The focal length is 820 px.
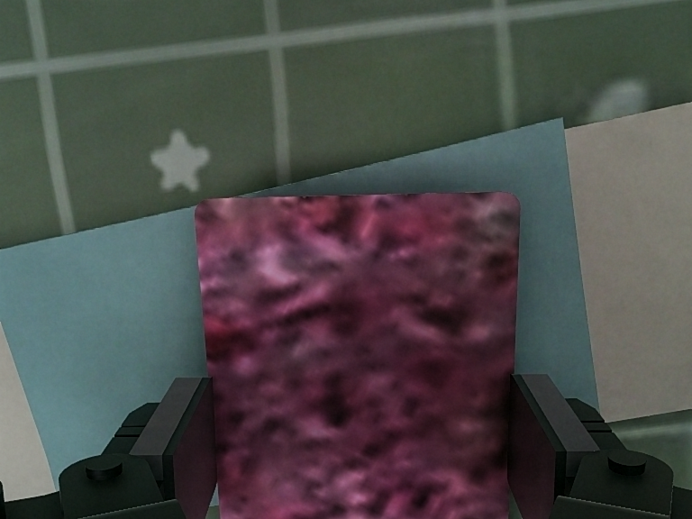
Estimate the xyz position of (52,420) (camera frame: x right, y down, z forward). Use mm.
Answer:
(-65, 36, 182)

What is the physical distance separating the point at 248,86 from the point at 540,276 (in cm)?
7.4

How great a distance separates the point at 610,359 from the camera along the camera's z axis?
0.181 metres

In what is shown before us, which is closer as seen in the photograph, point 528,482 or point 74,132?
point 528,482

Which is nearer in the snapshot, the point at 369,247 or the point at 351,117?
the point at 369,247

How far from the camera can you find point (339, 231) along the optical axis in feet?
0.486

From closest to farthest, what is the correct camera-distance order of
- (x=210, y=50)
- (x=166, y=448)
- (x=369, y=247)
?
(x=166, y=448) → (x=369, y=247) → (x=210, y=50)

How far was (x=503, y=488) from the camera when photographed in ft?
0.519

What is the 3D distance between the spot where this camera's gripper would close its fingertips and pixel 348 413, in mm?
4

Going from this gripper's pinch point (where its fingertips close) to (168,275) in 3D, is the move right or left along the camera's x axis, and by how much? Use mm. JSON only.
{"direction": "left", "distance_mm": 41}

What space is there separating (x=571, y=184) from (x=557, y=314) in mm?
28

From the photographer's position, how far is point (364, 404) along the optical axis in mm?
155

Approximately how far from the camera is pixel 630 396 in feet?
0.601

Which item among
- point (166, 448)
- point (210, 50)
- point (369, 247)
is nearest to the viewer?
point (166, 448)

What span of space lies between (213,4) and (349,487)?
0.330ft

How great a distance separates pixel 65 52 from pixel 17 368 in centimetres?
6.9

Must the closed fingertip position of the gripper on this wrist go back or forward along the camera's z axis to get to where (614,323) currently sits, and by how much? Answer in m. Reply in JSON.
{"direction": "forward", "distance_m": 0.025}

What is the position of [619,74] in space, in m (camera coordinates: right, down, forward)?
(0.057, -0.039, 0.171)

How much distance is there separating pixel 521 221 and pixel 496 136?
0.062 ft

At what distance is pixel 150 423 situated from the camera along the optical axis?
13.1 cm

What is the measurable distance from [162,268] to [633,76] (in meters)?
0.108

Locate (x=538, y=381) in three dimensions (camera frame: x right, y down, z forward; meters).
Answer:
(0.035, 0.022, 0.148)

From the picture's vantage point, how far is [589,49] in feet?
0.557

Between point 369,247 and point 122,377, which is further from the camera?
point 122,377

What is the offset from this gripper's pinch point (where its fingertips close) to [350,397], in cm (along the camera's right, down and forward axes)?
(-0.2, -0.6, -0.1)

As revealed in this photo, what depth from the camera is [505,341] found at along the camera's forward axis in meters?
0.152

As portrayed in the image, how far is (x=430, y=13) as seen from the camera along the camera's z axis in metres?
0.168
